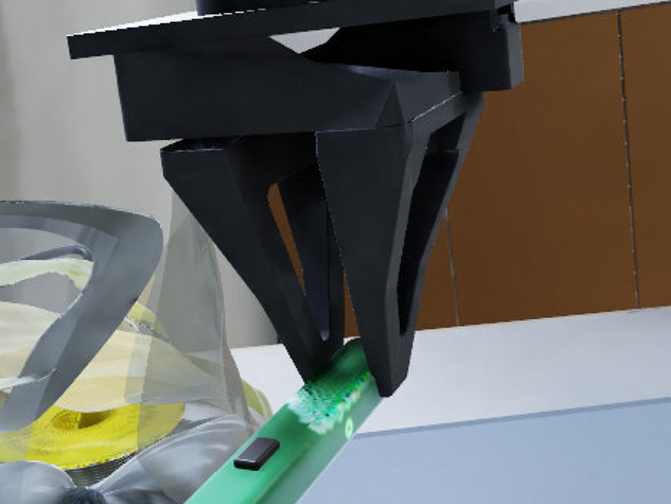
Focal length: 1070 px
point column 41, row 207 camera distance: 260 mm.
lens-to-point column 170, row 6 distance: 1895 mm.
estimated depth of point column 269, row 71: 238 mm.
